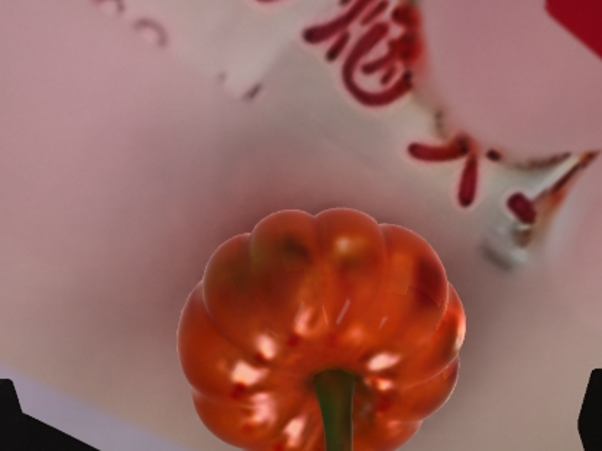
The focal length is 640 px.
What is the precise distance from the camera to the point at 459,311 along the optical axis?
0.614 ft

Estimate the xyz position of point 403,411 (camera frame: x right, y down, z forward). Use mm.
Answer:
(29, 53, 182)

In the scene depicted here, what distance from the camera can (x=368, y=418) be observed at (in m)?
0.185

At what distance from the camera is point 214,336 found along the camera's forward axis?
17.7 centimetres

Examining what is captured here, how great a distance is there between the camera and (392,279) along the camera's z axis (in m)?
0.173

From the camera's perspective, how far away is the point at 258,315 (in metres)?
0.170

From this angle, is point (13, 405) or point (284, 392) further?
point (284, 392)

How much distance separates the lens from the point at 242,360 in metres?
0.174

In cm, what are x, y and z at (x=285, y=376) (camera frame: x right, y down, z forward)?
(-0.4, 4.2, 17.7)

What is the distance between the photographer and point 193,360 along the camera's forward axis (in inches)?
7.12

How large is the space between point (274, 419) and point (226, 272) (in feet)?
0.146

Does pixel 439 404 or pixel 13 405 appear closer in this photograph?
pixel 13 405

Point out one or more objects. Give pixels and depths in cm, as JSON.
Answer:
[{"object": "orange pumpkin", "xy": [349, 367], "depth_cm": 17.7}]

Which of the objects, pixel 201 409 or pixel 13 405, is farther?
pixel 201 409

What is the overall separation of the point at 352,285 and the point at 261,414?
0.047 m

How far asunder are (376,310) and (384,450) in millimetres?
50

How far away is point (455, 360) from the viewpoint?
0.192m
